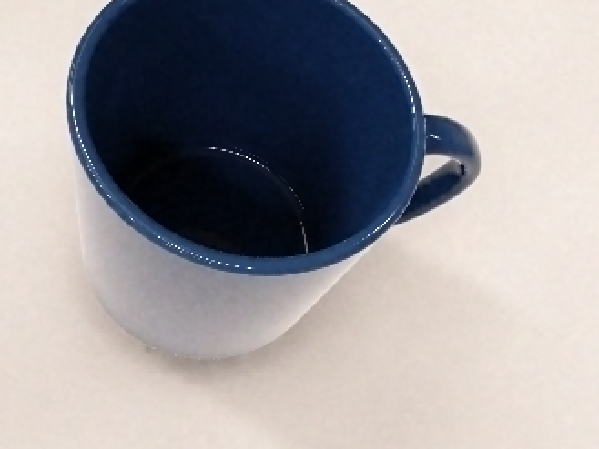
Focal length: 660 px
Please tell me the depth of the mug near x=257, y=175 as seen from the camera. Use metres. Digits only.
0.240

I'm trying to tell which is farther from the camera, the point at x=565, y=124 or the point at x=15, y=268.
point at x=565, y=124

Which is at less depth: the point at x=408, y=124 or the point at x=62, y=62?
point at x=408, y=124

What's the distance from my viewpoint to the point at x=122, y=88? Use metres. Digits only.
0.177

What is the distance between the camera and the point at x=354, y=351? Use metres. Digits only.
0.231

